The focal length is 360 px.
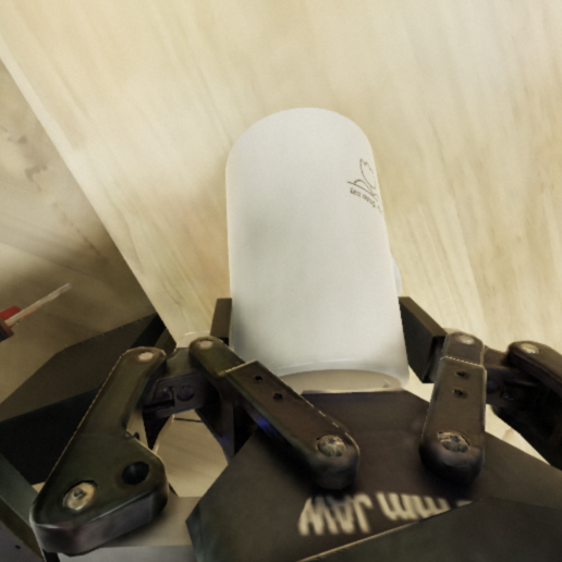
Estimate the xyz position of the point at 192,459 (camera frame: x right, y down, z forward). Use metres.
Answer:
(-0.334, 0.670, 1.299)

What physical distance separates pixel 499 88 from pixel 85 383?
32.44 inches

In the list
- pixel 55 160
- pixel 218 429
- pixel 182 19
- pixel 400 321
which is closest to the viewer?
pixel 218 429

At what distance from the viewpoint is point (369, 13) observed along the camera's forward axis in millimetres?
213

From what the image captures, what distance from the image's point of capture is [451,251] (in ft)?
0.858

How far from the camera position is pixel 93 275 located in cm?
103.9

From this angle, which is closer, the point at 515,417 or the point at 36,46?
the point at 515,417

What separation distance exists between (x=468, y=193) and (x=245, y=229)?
17.1 centimetres

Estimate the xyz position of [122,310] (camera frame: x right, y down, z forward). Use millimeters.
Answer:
(-493, 95, 1079)

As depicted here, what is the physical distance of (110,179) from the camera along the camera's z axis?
0.257 m

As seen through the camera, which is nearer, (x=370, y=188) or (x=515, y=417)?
(x=515, y=417)

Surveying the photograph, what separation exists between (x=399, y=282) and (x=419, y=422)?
5.70 inches

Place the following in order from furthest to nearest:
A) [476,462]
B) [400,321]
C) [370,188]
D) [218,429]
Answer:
1. [370,188]
2. [400,321]
3. [218,429]
4. [476,462]

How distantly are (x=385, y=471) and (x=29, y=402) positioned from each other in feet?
3.103

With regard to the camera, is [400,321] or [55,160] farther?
[55,160]

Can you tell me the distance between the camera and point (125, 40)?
224 mm

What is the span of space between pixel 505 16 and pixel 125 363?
26.5 cm

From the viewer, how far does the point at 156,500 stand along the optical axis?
0.068 m

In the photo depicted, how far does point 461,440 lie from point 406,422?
1.6 centimetres

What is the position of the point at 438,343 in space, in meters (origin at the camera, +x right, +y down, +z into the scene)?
(0.057, 0.023, 0.133)

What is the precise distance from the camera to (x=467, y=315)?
0.279 metres

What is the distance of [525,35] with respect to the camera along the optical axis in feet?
0.701

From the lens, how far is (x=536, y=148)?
0.235 meters
